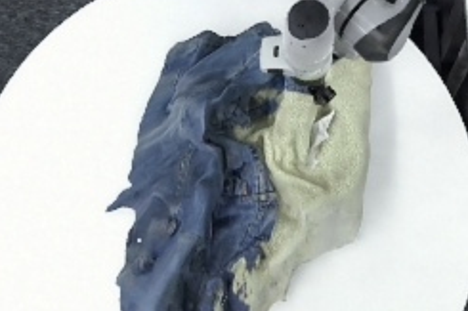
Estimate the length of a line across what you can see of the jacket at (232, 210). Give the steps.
Physical span ≈ 50.1 cm
Endpoints: (130, 171), (334, 249)
Apparent span = √((334 − 130)² + (249 − 171)²) = 218 px
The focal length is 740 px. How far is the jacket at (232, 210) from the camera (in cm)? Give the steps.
Depth = focal length × physical span / apparent span = 740 × 50.1 / 218 = 170.1 cm
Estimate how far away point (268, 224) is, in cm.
160.9
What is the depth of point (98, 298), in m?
1.65
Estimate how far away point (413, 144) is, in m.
1.71
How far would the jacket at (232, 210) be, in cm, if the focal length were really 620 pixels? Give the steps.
Depth = focal length × physical span / apparent span = 620 × 50.1 / 218 = 142.5 cm
